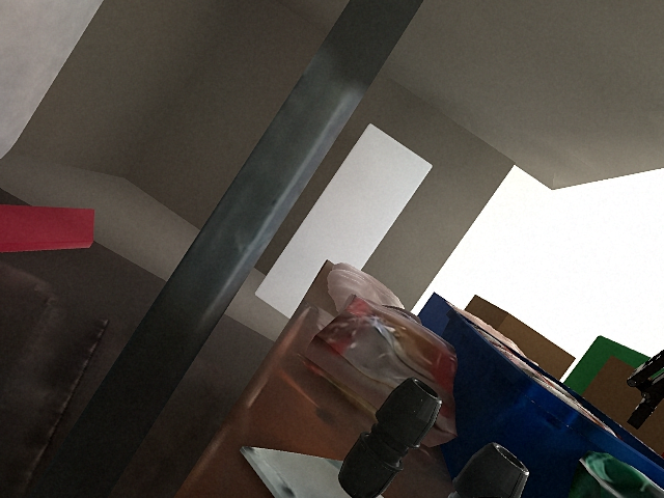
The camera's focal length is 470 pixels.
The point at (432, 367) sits 667 millimeters from the camera.
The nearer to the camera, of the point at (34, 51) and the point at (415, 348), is the point at (34, 51).
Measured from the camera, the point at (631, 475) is 494 millimeters away.
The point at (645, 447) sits 754 millimeters from the camera.
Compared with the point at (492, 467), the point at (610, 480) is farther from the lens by 136 millimeters.
